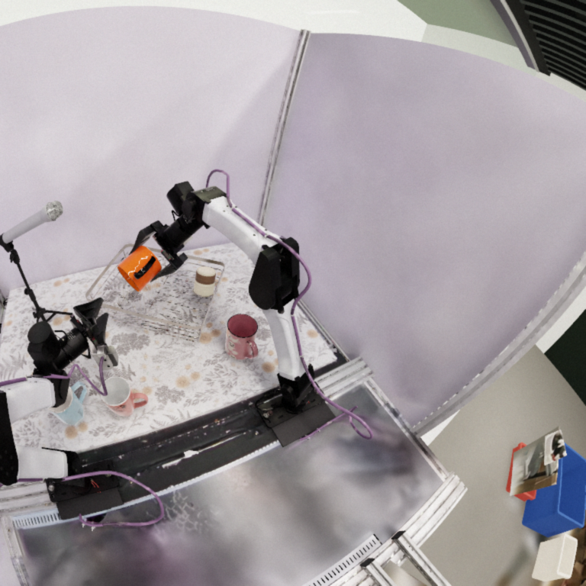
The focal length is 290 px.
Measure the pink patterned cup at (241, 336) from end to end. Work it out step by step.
Real span ≈ 13.7 cm
Edges: (241, 313), (241, 359)
Span in the image = 359 − 313 = 46 px
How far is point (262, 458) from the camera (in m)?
0.635
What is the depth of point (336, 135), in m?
0.802
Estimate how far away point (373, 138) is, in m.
0.697
